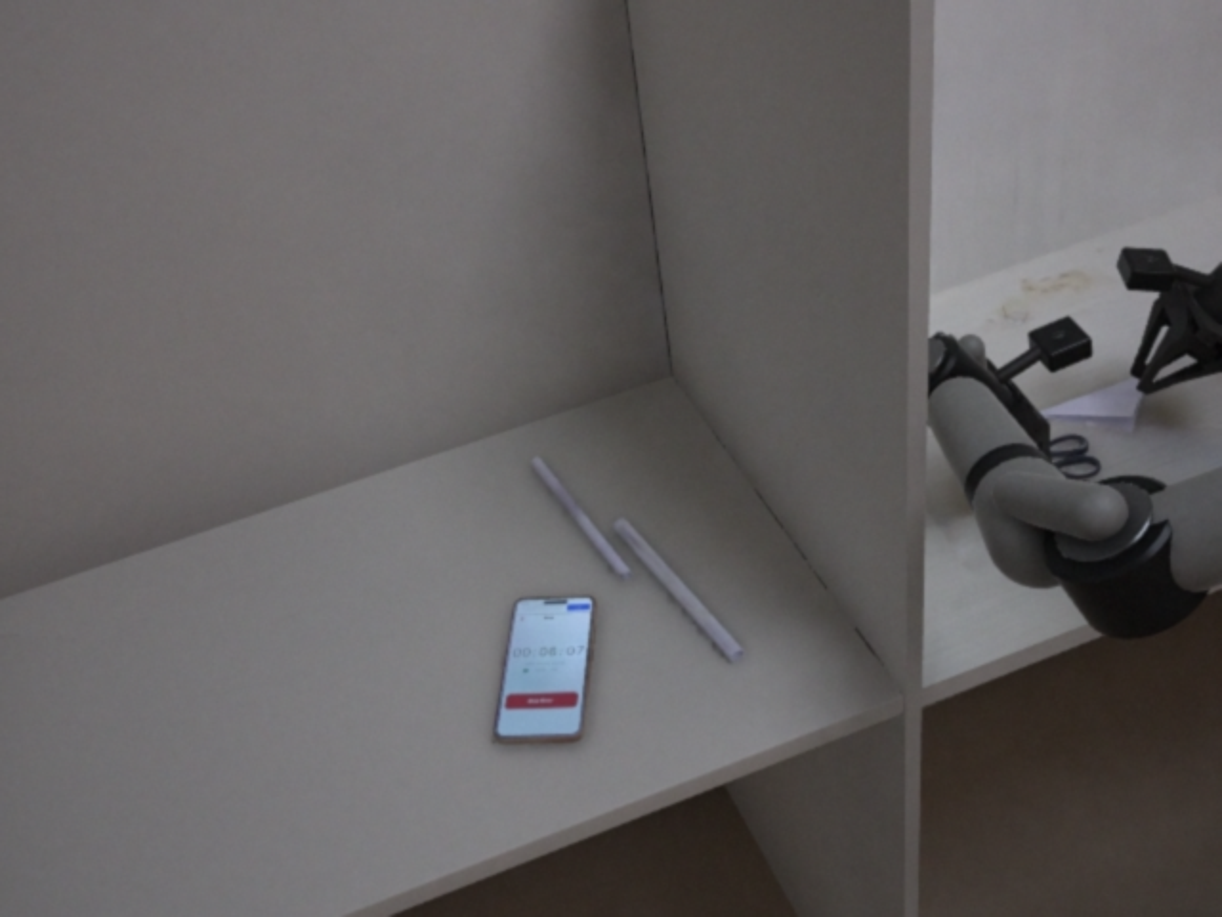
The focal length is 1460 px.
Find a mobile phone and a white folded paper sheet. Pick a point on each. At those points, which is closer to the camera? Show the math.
Mobile phone: at (531, 702), depth ≈ 128.1 cm
White folded paper sheet: at (1110, 413), depth ≈ 146.6 cm
Compare the depths: 128.1 < 146.6
Closer: mobile phone
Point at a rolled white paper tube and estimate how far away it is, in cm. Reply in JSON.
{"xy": [697, 614], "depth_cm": 133.3}
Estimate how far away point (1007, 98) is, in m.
1.56
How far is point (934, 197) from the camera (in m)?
1.60
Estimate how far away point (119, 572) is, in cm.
149.6
